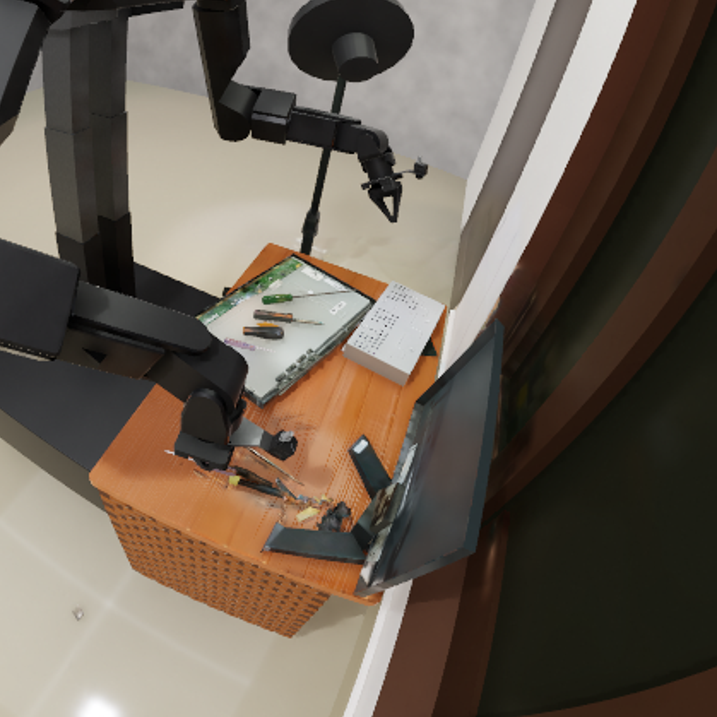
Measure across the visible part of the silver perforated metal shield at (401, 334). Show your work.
Physical size ≈ 13.0 cm
Endpoints: (366, 316), (424, 346)
Size in the image = √((424 - 366)² + (346 - 316)²) = 65 px
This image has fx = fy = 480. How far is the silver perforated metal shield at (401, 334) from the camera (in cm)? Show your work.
Depth = focal length · physical size / size in the image = 480 · 13.0 / 65 = 96.0 cm
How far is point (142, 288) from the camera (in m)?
1.281
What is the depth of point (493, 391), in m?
0.559
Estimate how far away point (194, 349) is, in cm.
46.5
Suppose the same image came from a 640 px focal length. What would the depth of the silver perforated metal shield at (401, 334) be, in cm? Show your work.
Depth = focal length · physical size / size in the image = 640 · 13.0 / 65 = 128.0 cm
